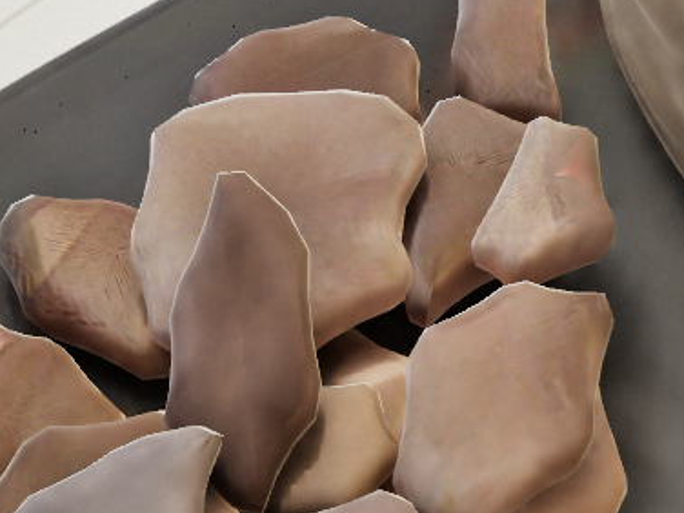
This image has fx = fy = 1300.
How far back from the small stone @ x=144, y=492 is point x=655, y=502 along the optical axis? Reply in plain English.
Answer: How much farther point x=655, y=502 is than the small stone @ x=144, y=492 from the camera: 41 mm.
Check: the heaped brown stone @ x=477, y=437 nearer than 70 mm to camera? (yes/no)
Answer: no
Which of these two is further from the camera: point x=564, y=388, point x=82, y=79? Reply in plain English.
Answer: Checking point x=564, y=388 against point x=82, y=79, the farther from the camera turns out to be point x=82, y=79.
